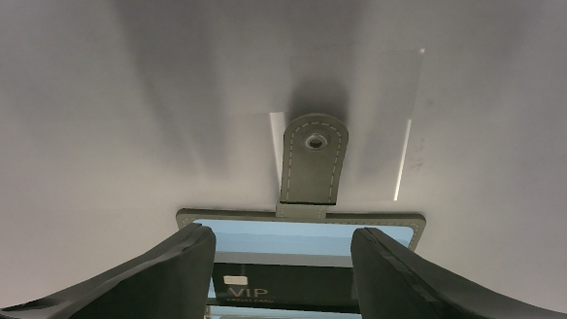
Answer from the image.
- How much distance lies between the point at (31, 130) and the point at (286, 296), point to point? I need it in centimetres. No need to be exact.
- 14 centimetres
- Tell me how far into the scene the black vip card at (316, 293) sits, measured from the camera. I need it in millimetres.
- 218 millimetres
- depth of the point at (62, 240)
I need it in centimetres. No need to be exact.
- 20 centimetres
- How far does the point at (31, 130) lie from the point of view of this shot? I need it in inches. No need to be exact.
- 6 inches
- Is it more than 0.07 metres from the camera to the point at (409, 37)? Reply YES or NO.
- YES
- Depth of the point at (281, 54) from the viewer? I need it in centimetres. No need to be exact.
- 12 centimetres
